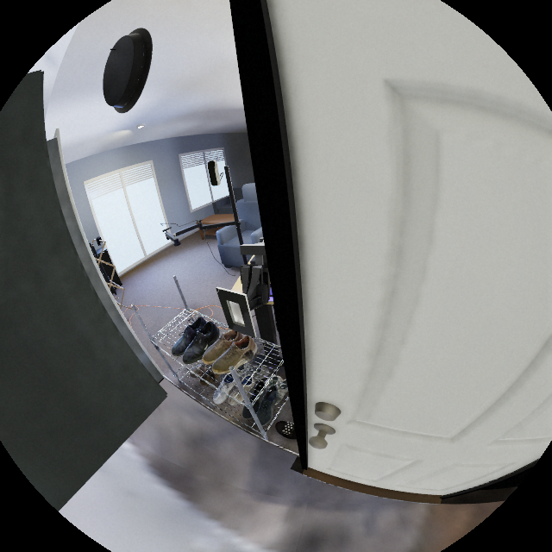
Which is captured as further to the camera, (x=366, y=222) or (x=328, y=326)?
(x=328, y=326)

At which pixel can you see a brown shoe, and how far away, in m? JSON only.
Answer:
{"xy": [247, 349], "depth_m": 1.136}

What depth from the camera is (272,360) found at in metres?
1.687

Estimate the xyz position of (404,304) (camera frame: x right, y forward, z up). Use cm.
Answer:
(14.8, 22.5, -3.3)

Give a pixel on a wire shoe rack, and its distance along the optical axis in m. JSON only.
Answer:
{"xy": [247, 406], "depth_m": 0.909}

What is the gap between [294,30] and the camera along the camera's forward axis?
4.56 inches

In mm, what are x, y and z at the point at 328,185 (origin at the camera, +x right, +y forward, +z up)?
(50, 197, 88)

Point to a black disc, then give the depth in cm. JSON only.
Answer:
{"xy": [121, 84], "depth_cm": 28.3}

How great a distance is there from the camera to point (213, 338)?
127.5 centimetres

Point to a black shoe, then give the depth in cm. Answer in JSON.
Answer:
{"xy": [205, 338], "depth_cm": 123.0}

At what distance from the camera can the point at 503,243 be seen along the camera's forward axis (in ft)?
0.421

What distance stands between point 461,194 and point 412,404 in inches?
13.71

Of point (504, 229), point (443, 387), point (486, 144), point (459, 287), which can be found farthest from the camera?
point (443, 387)

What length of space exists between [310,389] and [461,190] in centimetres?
42.2

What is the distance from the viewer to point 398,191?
0.171 meters

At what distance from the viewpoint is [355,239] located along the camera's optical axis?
0.213 metres

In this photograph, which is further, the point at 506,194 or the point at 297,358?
the point at 297,358

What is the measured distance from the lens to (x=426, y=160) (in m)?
0.142

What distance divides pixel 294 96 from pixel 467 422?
59.6cm

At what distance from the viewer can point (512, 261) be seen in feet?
0.419

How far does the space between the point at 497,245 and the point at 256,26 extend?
0.310m
